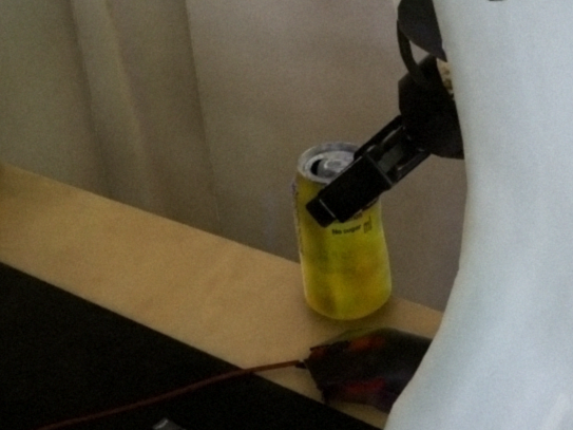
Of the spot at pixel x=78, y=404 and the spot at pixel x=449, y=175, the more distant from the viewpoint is the spot at pixel x=449, y=175.
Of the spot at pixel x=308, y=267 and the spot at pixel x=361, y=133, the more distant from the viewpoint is the spot at pixel x=361, y=133.
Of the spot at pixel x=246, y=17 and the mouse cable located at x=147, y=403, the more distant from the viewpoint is the spot at pixel x=246, y=17.
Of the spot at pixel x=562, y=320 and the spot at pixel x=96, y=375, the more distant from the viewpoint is the spot at pixel x=96, y=375.
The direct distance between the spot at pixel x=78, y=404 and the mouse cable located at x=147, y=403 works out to 0.05 meters.
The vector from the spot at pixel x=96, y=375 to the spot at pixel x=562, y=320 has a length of 0.78 meters.
